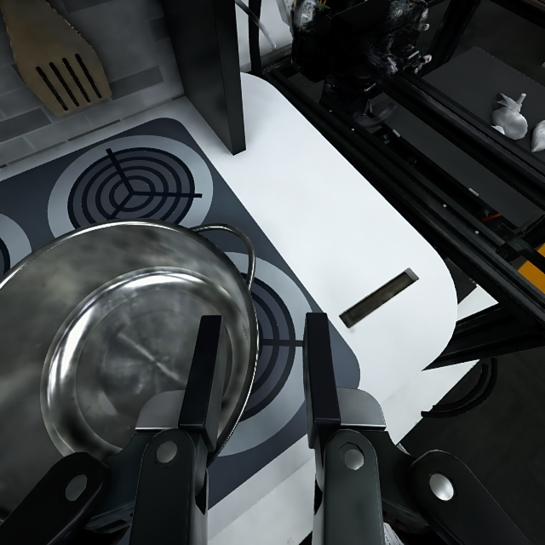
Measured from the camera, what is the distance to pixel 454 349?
0.34m

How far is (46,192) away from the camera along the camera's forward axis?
216 mm

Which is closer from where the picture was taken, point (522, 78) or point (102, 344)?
point (102, 344)

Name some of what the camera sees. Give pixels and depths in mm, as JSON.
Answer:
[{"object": "wooden spatula", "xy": [43, 32], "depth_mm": 171}]

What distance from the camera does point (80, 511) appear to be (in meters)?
0.06

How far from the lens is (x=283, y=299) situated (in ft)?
0.61

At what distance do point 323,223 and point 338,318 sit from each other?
6.9 cm

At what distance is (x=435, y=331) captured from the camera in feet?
0.59

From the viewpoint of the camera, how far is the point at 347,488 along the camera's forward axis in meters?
0.06

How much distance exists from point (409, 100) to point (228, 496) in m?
0.36

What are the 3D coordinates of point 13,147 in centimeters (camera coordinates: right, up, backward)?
(-19.2, 9.2, -21.9)

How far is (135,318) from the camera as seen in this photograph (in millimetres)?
178

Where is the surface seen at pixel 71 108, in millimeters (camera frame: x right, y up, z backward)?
(-141, 115, -208)

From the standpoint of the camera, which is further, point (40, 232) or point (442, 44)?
point (442, 44)

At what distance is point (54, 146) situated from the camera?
0.768ft

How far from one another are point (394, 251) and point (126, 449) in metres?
0.18

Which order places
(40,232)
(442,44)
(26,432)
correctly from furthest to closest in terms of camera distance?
(442,44), (40,232), (26,432)

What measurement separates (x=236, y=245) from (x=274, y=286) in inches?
1.55
